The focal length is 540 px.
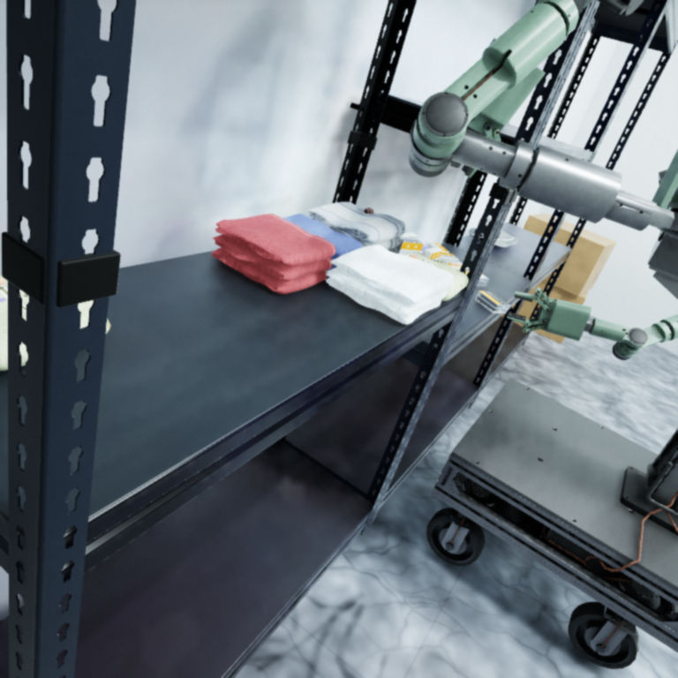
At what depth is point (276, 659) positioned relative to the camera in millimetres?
1085

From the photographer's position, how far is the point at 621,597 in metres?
1.121

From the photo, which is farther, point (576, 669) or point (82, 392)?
point (576, 669)

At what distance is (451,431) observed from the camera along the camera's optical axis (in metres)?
1.991

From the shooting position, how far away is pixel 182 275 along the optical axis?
813 mm

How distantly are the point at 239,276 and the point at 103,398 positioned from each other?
0.385 meters

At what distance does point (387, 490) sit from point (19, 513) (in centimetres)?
115.9

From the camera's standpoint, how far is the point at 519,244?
2428 mm

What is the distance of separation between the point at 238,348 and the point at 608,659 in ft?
3.970

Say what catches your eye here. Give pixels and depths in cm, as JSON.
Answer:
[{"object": "grey striped folded towels", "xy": [374, 229], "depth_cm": 103.4}, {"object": "red folded towel", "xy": [305, 259], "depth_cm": 84.6}, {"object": "white folded towel", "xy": [392, 267], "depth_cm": 93.1}]

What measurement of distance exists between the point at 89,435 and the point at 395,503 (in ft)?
4.363

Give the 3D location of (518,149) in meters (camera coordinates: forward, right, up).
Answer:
(0.737, 0.247, 0.260)

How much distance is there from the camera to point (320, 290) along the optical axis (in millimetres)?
912

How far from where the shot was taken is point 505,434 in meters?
1.365

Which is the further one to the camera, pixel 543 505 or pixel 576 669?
pixel 576 669

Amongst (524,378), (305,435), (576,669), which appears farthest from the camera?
(524,378)

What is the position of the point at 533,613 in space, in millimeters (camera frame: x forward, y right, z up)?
(1365, 495, -700)

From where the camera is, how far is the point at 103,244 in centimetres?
29.3
